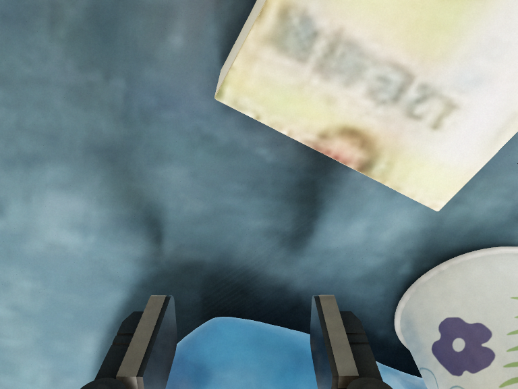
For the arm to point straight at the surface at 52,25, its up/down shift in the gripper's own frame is 91 millimetres up.
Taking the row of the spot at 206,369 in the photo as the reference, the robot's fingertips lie above it.
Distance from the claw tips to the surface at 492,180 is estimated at 97 millimetres.
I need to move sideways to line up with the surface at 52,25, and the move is 50 millimetres left.
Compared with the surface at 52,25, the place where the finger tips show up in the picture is lower.
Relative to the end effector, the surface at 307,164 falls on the right.
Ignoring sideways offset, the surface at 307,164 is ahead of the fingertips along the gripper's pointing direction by 20 millimetres.
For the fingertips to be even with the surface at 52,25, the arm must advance 9 millimetres.
